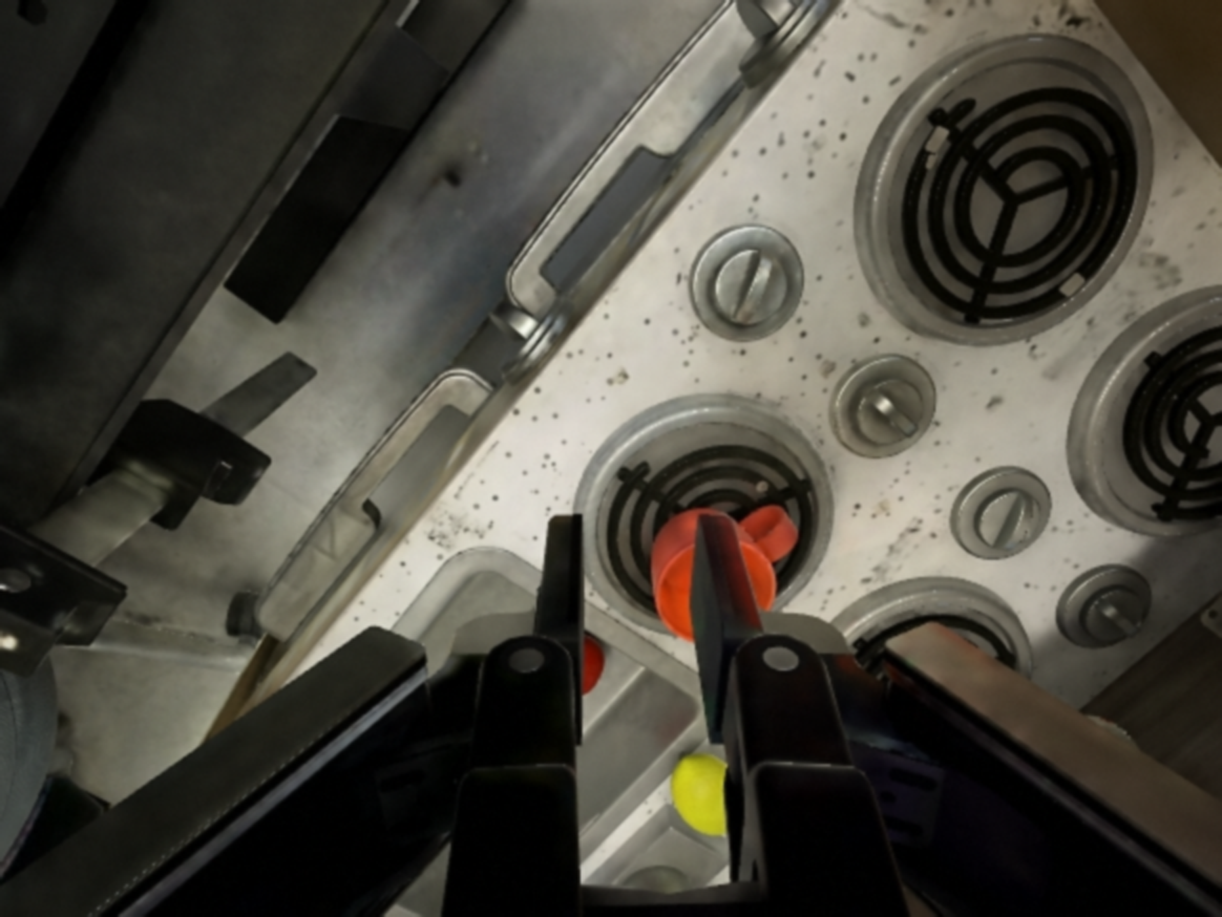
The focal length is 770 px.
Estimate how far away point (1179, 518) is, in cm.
39.9
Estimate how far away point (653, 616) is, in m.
0.402
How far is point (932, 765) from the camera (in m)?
0.093
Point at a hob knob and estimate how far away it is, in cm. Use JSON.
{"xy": [745, 287], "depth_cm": 33.9}
